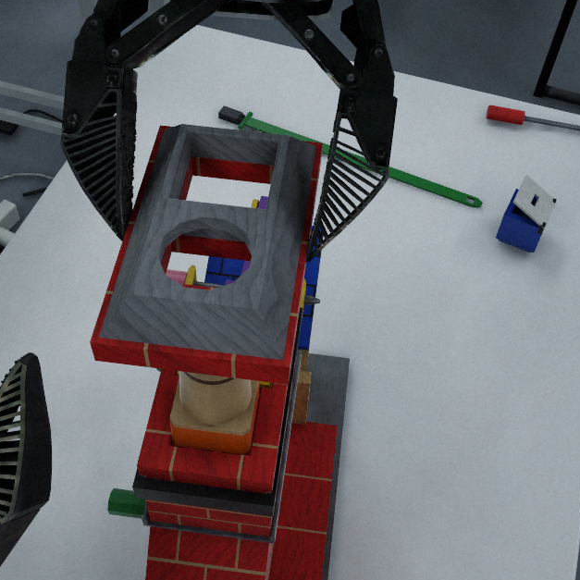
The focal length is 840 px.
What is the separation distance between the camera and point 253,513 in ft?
1.493

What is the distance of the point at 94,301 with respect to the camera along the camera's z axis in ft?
2.700

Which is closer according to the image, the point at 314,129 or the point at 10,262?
the point at 10,262

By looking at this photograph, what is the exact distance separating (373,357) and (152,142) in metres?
0.369

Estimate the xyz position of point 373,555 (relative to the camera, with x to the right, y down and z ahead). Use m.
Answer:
(0.067, 0.215, 0.681)

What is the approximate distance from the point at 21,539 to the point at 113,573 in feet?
0.265

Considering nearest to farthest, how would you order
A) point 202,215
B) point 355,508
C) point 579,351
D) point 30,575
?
1. point 202,215
2. point 30,575
3. point 355,508
4. point 579,351

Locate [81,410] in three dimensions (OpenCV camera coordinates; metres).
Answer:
(-0.186, 0.107, 0.750)

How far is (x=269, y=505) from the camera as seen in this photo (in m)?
0.444

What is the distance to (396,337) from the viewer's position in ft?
2.659

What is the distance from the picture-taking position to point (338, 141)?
0.361m

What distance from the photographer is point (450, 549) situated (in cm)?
68.6

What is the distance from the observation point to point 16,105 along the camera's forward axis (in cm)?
213.4

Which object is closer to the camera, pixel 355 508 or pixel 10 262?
pixel 355 508

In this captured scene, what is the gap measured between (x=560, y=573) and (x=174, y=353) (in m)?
0.473

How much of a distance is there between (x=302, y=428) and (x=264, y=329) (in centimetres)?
31.1

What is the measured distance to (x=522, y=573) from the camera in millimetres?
676
